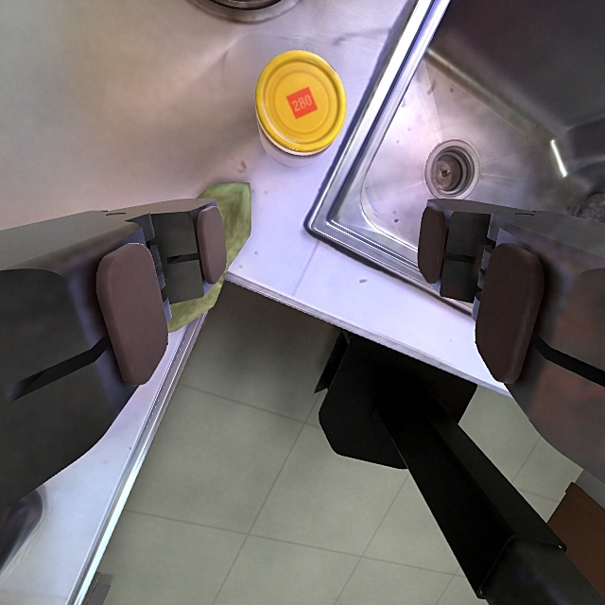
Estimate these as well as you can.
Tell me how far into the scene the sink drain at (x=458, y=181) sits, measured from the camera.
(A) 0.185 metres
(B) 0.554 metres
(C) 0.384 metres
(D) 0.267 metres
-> B
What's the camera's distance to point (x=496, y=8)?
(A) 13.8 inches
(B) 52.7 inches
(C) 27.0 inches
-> A
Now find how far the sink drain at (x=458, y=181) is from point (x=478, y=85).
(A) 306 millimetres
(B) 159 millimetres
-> B
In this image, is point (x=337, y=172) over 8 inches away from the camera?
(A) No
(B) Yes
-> B
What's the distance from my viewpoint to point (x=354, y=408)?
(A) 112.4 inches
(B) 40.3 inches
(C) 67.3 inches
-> B
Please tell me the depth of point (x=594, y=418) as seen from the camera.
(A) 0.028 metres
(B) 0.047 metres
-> B
